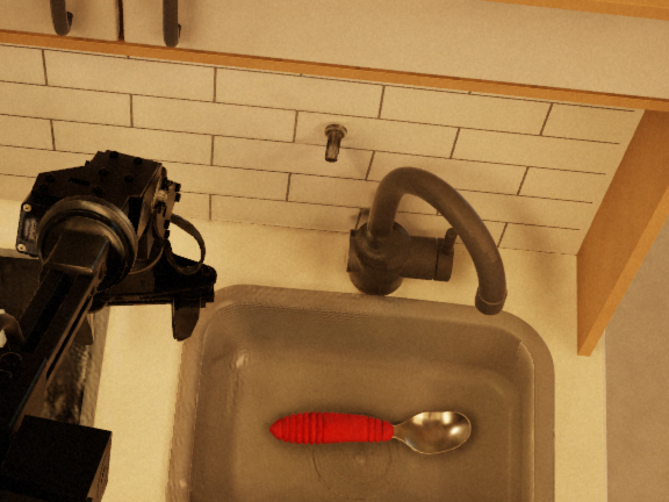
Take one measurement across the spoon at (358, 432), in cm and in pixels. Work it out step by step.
Actual span ≈ 13.6 cm
Endpoints: (270, 432), (470, 432)
Span in pixels = 470 − 270 = 200 px
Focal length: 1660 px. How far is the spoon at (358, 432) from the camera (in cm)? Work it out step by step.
Distance from the camera = focal length × actual span / span in pixels = 1660 × 13.6 / 200 = 112.9 cm
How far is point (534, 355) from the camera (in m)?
1.10
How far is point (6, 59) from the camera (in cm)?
96.8
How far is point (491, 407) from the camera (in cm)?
115.9
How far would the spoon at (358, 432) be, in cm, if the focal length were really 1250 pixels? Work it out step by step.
Distance from the camera = focal length × actual span / span in pixels = 1250 × 13.6 / 200 = 85.0 cm
